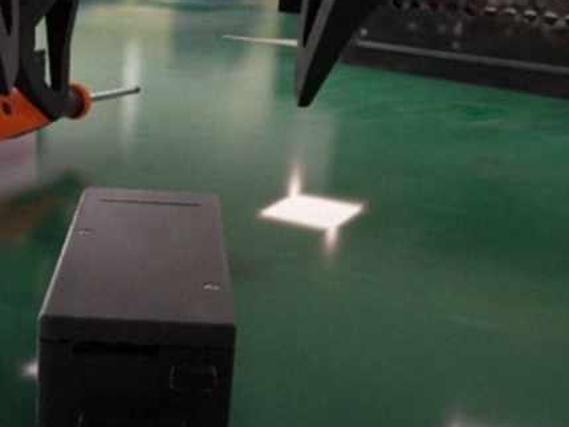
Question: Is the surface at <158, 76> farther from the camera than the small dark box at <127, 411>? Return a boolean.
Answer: True

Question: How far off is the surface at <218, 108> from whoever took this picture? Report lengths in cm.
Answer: 62.0 cm

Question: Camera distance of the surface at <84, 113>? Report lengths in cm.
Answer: 47.7 cm

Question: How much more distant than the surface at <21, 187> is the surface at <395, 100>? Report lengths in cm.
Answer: 31.4 cm

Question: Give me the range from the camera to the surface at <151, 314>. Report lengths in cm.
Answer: 19.7 cm

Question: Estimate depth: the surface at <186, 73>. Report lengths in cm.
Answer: 75.7 cm

